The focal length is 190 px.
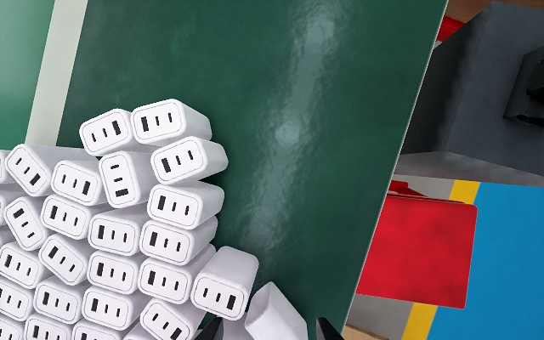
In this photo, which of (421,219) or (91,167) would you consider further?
(421,219)

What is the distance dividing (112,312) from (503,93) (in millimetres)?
388

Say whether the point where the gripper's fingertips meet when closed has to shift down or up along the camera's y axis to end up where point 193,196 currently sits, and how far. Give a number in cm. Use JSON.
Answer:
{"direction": "up", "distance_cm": 5.4}

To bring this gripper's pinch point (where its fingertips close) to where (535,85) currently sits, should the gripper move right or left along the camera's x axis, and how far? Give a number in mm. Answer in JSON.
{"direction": "right", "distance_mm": 210}

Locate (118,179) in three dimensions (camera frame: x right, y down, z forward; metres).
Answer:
(-0.123, 0.008, 0.154)

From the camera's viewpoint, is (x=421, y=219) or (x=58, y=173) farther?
(x=421, y=219)

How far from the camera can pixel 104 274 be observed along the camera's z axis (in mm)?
156

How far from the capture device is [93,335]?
15.9 centimetres

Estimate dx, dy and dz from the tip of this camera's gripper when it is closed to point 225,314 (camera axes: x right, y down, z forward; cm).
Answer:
(-3.5, 3.7, 5.4)

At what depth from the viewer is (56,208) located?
0.160 meters

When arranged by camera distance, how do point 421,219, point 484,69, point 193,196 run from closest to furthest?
point 193,196 < point 484,69 < point 421,219

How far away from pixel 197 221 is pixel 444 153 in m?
0.237

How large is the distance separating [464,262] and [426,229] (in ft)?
0.367

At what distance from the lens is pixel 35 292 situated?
0.163m

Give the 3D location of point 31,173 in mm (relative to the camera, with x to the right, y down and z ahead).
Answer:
(-201, 3, 160)

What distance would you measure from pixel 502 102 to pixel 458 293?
49.4 centimetres

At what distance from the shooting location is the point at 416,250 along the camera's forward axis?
45.0cm

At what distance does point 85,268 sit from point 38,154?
0.104 meters

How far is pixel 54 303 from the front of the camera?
16.1 cm

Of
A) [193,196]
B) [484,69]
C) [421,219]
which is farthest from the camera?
[421,219]

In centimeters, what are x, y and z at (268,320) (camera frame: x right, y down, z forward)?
(-0.3, 12.0, 15.3)

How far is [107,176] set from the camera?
15.4 cm

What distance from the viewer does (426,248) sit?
448mm

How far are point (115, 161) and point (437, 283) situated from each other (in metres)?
0.650

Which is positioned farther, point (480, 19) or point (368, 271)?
point (368, 271)

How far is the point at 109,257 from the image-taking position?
15.5 centimetres

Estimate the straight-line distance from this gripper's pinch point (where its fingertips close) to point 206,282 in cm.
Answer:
7.5
